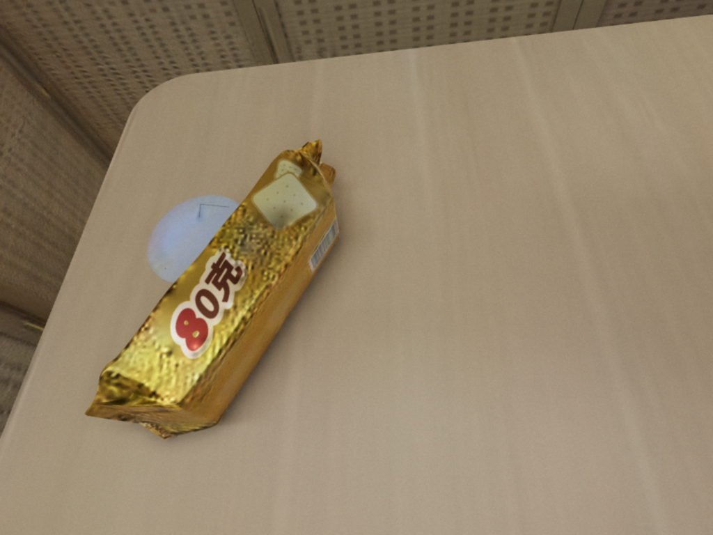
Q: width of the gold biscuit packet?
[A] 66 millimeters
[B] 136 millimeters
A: [A]
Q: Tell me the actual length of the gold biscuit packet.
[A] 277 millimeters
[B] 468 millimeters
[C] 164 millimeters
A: [C]
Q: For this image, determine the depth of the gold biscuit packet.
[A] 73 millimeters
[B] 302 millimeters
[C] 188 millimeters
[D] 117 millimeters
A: [C]
